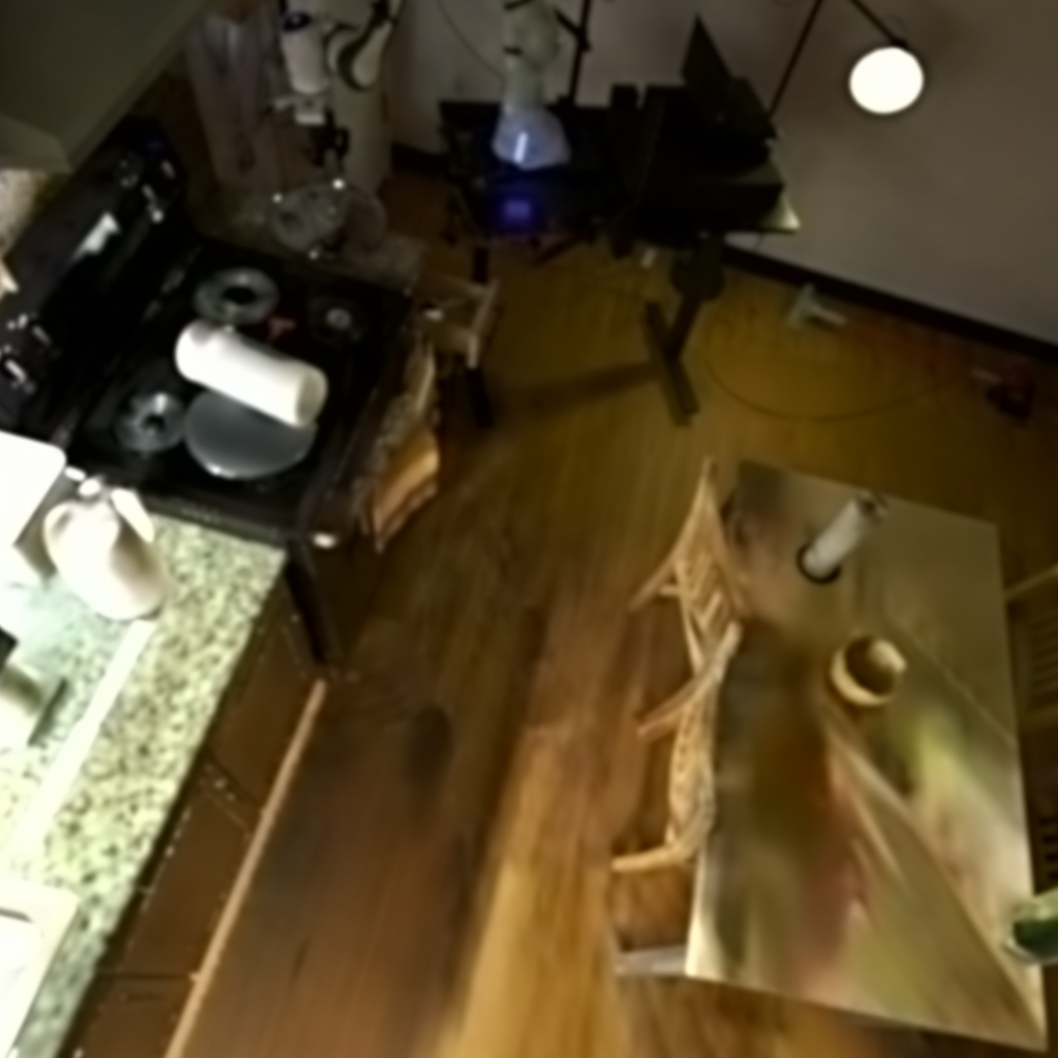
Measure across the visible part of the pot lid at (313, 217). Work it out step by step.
Physical size ≈ 31.6 cm
Edges: (264, 217), (384, 217)
Size in the image = 384 − 264 = 120 px
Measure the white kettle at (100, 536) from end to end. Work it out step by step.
Physical size ≈ 26.0 cm
Edges: (78, 493), (140, 615)
Size in the image = √((140 − 78)² + (615 − 493)²) = 137 px
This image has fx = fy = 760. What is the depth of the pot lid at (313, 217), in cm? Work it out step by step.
Depth = focal length × physical size / size in the image = 760 × 31.6 / 120 = 200.1 cm
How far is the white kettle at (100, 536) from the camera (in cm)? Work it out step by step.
Depth = focal length × physical size / size in the image = 760 × 26.0 / 137 = 144.2 cm
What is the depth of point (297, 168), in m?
2.584
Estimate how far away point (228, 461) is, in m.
1.562
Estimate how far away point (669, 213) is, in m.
2.307
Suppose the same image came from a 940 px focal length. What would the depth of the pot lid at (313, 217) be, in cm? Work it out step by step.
Depth = focal length × physical size / size in the image = 940 × 31.6 / 120 = 247.5 cm
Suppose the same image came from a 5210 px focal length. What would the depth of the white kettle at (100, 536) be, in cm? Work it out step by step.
Depth = focal length × physical size / size in the image = 5210 × 26.0 / 137 = 988.8 cm
